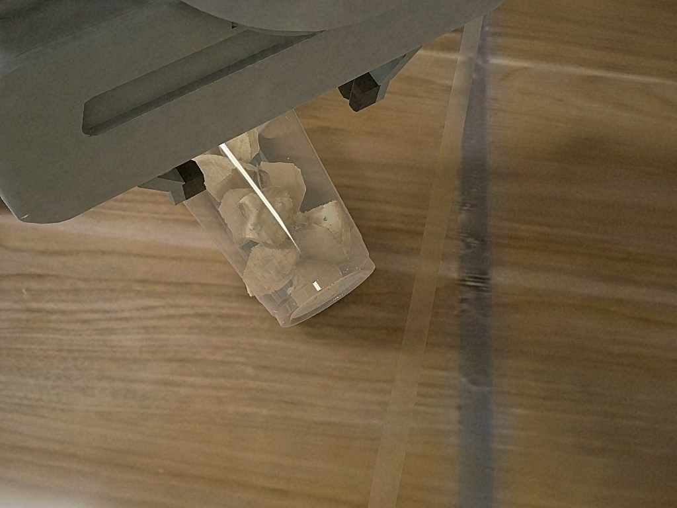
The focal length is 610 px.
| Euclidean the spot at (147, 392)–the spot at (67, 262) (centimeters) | 9.5 |
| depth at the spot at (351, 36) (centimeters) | 19.8 |
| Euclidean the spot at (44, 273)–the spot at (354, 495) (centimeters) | 21.7 |
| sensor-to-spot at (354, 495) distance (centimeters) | 31.8 |
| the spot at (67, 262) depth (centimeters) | 36.1 |
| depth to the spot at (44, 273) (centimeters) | 35.7 |
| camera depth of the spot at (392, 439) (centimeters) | 33.0 |
